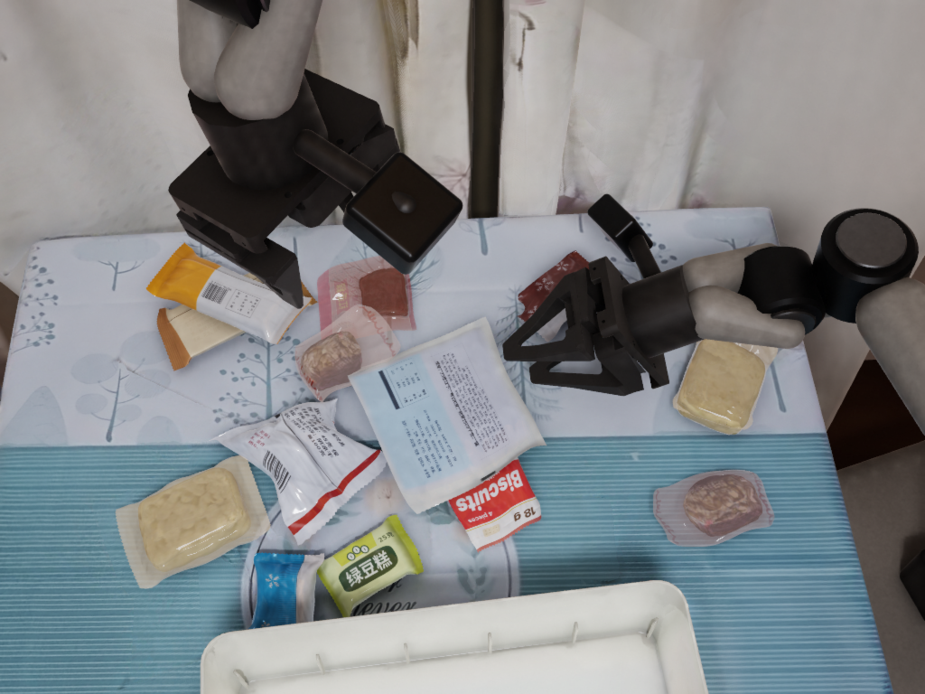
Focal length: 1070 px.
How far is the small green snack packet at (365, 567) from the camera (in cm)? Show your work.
Real span ≈ 7.4 cm
Opposite edges: (327, 591), (411, 540)
Span in the image = √((411 - 327)² + (591 - 540)²) = 98 px
Depth = focal length · real span / span in the image = 1070 · 7.4 / 98 = 80.8 cm
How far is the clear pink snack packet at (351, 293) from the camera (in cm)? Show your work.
Real span ≈ 8.3 cm
Opposite edges: (317, 293), (411, 293)
Span in the image = 411 - 317 = 94 px
Depth = focal length · real span / span in the image = 1070 · 8.3 / 94 = 94.5 cm
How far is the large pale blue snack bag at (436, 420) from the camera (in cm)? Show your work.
Real span ≈ 12.0 cm
Opposite edges: (380, 446), (513, 385)
Span in the image = √((513 - 380)² + (446 - 385)²) = 146 px
Depth = focal length · real span / span in the image = 1070 · 12.0 / 146 = 87.9 cm
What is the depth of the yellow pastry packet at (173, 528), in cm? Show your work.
Real span ≈ 10.8 cm
Opposite edges: (124, 551), (258, 491)
Span in the image = √((258 - 124)² + (551 - 491)²) = 147 px
Depth = focal length · real span / span in the image = 1070 · 10.8 / 147 = 78.6 cm
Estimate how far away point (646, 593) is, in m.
0.73
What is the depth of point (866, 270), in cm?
71.8
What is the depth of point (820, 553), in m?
0.82
